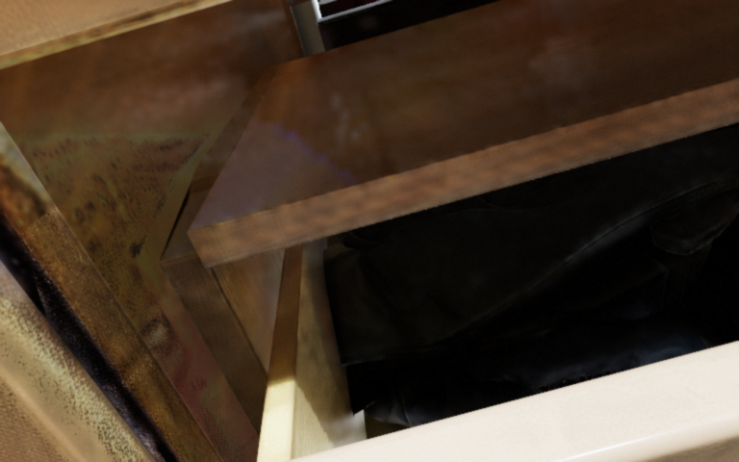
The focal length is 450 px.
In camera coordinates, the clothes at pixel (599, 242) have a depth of 25.7 centimeters.
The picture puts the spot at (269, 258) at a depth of 28.8 centimeters.
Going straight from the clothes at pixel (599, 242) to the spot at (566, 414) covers 18.8 centimeters.
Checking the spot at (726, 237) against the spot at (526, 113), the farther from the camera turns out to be the spot at (726, 237).
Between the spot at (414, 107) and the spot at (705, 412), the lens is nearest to the spot at (705, 412).
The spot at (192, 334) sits 28.4 centimeters from the camera.
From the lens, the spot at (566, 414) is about 9.6 centimeters away.
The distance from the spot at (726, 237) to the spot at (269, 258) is 29.1 centimeters.
